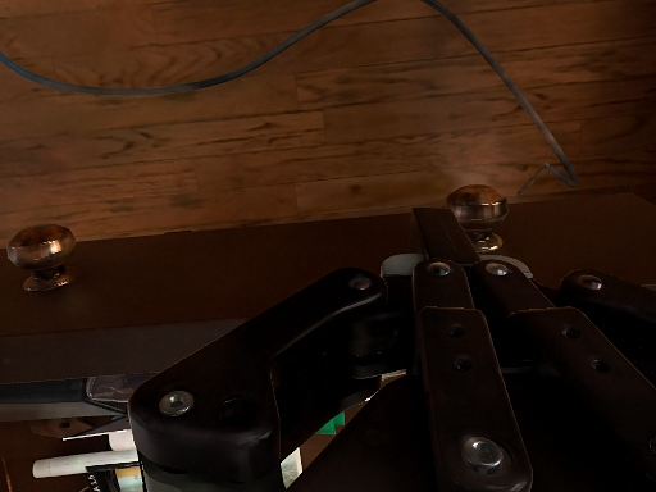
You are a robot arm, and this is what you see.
Input: From this vantage point, how far off is point (x=616, y=406)?
A. 2.2 cm
B. 7.9 cm
C. 4.2 cm
D. 15.0 cm
Output: B
Input: Is point (x=224, y=386) more distant from the camera than 20 cm?
A. Yes
B. No
Output: B
Input: How far away from the viewer does the white pen at (x=41, y=467) sit?
A. 49.6 cm
B. 29.6 cm
Output: B
Input: How far does the camera sit from point (x=247, y=300)?
A. 21.5 cm
B. 82.1 cm
C. 42.0 cm
D. 11.0 cm
Output: A
Input: Which would the camera see as farther away: point (x=255, y=483) or point (x=285, y=264)?
A. point (x=255, y=483)
B. point (x=285, y=264)
Output: B
Input: I'd like to know which is nearer the camera: point (x=423, y=463) or point (x=212, y=194).
A. point (x=212, y=194)
B. point (x=423, y=463)
Output: B
Input: Estimate the distance that separates point (x=212, y=194) and the white pen at (x=41, y=467).
A. 31.0 cm
B. 16.6 cm
C. 57.6 cm
Output: C
Input: Let me check the distance from point (x=423, y=463) to point (x=616, y=406).
A. 2.8 cm
B. 5.7 cm
C. 4.0 cm
Output: A
